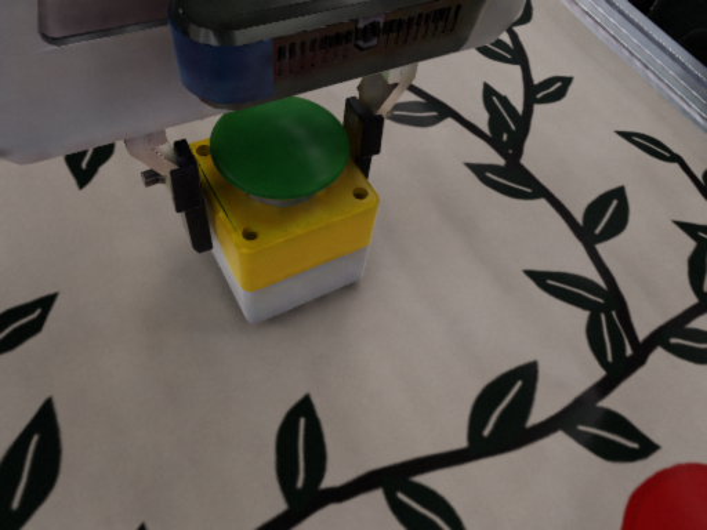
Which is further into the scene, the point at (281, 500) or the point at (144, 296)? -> the point at (144, 296)
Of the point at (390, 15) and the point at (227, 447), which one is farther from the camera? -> the point at (227, 447)
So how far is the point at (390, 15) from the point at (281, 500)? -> ~20.3 cm
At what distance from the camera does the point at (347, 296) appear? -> ~31.0 cm
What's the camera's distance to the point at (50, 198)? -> ~32.0 cm
